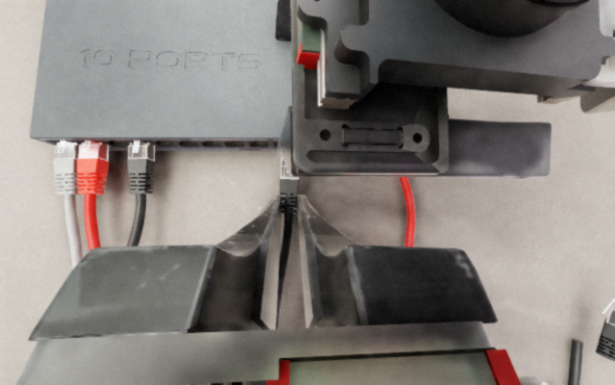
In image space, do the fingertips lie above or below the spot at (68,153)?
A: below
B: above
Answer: A
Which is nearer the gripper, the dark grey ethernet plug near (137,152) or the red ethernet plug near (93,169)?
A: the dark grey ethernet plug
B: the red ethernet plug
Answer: A
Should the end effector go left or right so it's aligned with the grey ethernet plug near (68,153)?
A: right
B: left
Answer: B
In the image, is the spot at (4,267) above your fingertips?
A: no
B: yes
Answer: A
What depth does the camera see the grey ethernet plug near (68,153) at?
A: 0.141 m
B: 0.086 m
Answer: A
